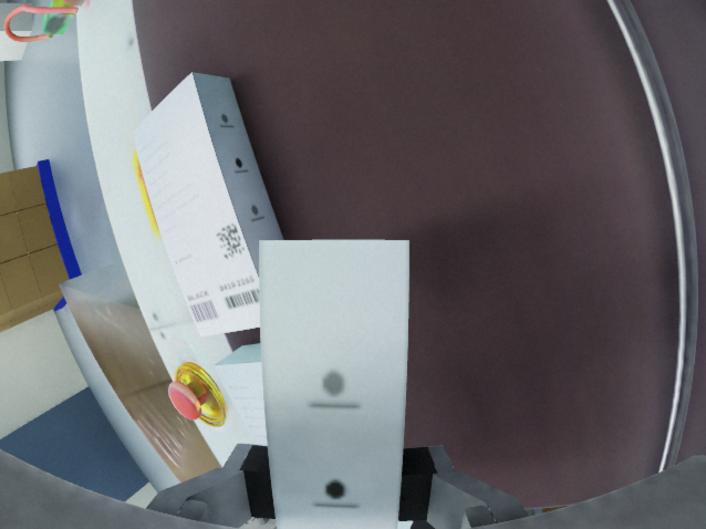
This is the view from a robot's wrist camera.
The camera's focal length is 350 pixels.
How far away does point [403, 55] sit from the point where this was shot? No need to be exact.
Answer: 6 in.
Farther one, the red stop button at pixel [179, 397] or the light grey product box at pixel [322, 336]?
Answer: The red stop button.
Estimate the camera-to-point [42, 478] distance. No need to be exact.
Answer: 2 in.
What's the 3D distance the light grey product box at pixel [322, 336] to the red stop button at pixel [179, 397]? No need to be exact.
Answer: 11 in.
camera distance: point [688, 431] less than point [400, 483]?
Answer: No.
